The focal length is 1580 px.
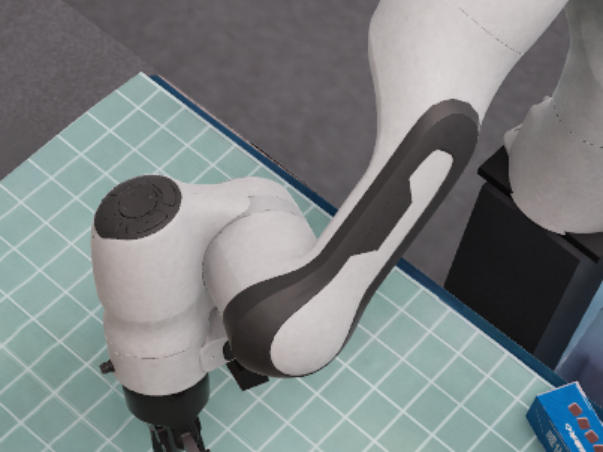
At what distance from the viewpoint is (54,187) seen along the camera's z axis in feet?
5.681

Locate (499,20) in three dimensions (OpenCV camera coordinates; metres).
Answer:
(0.142, -0.148, 1.152)

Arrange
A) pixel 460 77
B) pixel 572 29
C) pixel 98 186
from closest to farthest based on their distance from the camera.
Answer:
1. pixel 460 77
2. pixel 572 29
3. pixel 98 186

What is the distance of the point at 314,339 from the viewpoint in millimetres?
1185

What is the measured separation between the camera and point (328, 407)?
1.619 metres

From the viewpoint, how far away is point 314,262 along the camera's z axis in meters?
1.173

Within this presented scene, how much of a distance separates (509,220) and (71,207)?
0.498m

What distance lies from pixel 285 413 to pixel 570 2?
1.633 ft

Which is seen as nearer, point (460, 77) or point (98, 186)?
point (460, 77)

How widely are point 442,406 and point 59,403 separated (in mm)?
395

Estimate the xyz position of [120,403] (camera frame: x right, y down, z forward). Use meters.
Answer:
(-0.184, 0.180, 1.590)

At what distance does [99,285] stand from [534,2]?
0.395m

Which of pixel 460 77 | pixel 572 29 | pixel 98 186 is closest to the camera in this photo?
pixel 460 77

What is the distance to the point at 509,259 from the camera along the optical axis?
1.858 m

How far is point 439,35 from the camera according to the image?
1.156 meters

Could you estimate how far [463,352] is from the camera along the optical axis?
1676 millimetres

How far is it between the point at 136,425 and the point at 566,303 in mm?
579

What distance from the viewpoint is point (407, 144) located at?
1.152 m

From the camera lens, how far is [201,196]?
4.018 ft

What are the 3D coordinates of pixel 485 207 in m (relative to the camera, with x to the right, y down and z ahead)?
(0.211, -0.021, 1.830)

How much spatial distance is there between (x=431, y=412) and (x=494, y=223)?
296mm
